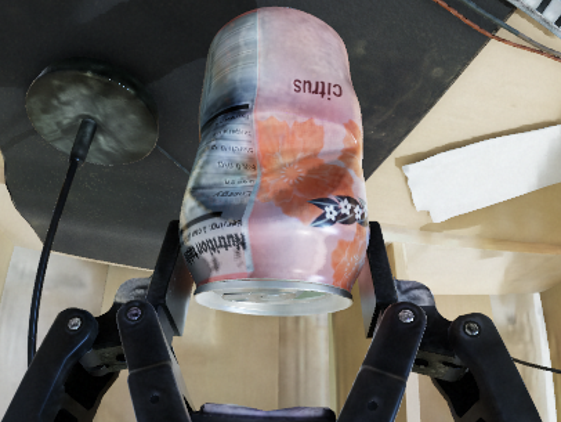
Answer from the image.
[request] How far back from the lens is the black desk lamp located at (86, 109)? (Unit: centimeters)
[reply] Its depth is about 27.6 cm.
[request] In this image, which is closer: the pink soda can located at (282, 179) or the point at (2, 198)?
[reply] The pink soda can located at (282, 179) is in front.
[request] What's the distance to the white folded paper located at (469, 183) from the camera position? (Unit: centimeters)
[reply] Maybe 40.1 cm.
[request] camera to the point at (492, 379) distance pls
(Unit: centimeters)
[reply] Maybe 8.2 cm.
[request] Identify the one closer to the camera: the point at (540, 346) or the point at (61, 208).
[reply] That would be the point at (61, 208).
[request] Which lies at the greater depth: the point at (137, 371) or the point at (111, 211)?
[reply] The more distant is the point at (111, 211).
